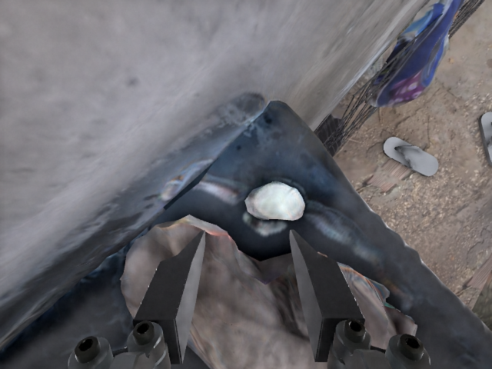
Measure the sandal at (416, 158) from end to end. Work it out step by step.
True size ~ 24.5 cm
Opposite edges: (384, 141), (437, 170)
Apparent size = sqrt((437 - 384)**2 + (170 - 141)**2) = 60 px
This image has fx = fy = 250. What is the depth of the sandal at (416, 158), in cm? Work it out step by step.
Distance = focal length * true size / apparent size = 250 * 24.5 / 60 = 102.1 cm
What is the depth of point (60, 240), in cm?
12.6
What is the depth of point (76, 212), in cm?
12.1
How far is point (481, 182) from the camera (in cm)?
106.5
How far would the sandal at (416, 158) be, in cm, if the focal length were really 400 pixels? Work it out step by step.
Distance = focal length * true size / apparent size = 400 * 24.5 / 60 = 163.3 cm
